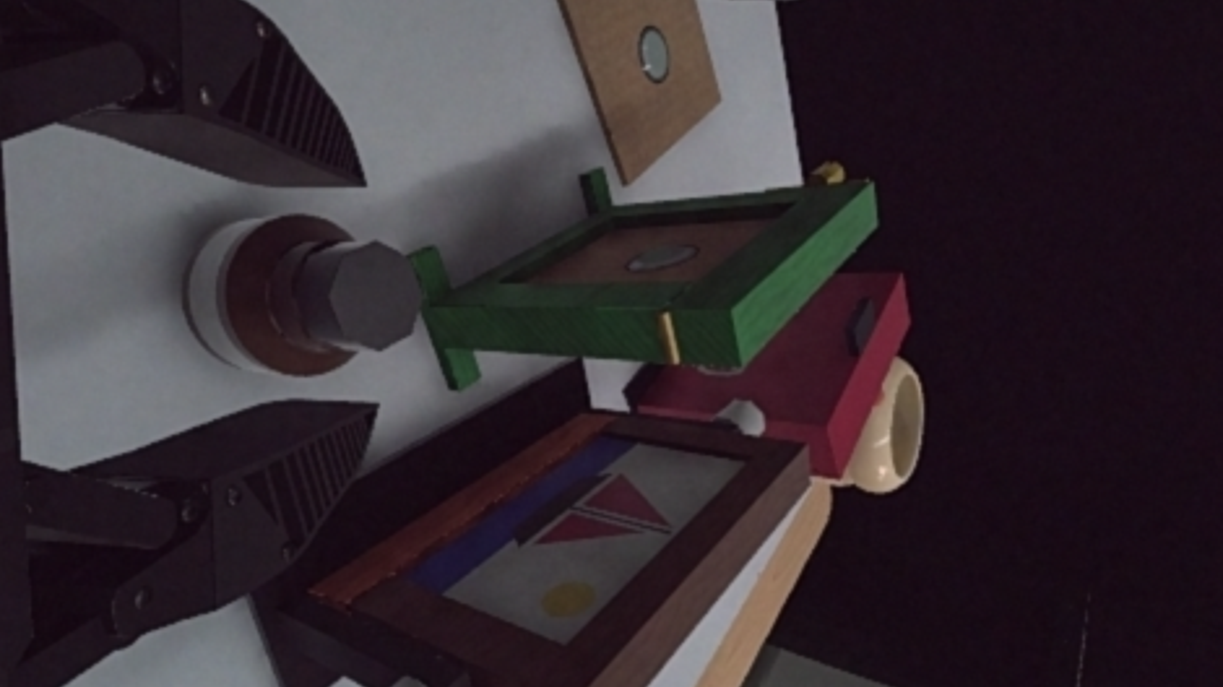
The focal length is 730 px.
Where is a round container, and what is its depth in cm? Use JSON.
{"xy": [243, 282], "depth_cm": 21.3}
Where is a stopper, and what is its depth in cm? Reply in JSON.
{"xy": [349, 287], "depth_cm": 20.3}
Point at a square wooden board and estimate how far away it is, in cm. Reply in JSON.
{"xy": [618, 50], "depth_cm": 39.4}
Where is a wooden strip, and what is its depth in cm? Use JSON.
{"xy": [349, 584], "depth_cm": 25.5}
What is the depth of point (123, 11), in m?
0.10
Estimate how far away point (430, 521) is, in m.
0.29
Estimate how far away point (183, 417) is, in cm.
23.4
